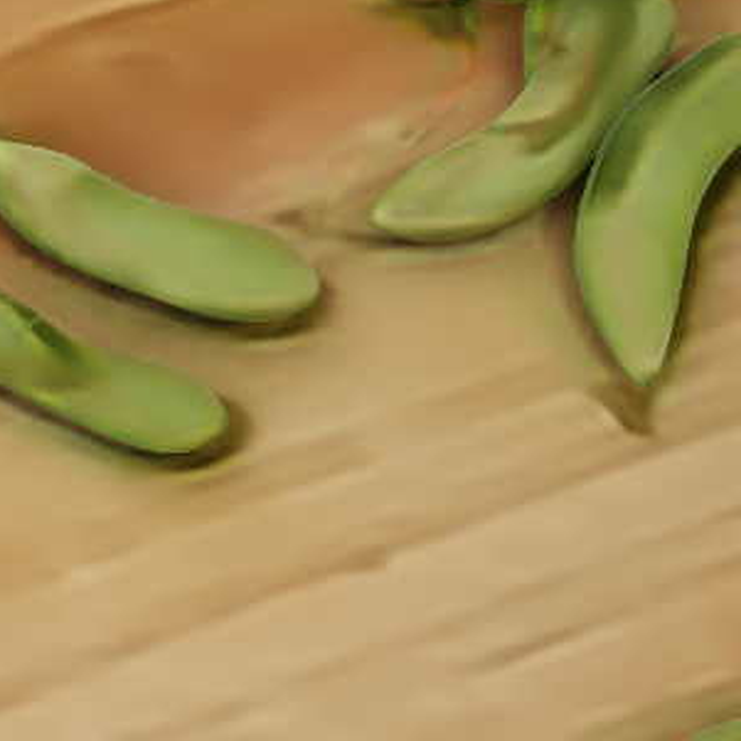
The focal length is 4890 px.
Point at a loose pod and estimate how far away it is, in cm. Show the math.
Location: (109, 225)
Endpoints: (123, 287), (156, 199)
Size in the image = sqrt((156 - 123)**2 + (287 - 199)**2) = 94 px
True size ~ 1.2 cm
Depth = focal length * true size / size in the image = 4890 * 1.2 / 94 = 62.4 cm
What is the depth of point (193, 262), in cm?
58.0
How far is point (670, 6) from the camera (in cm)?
60.5
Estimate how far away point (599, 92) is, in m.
0.594
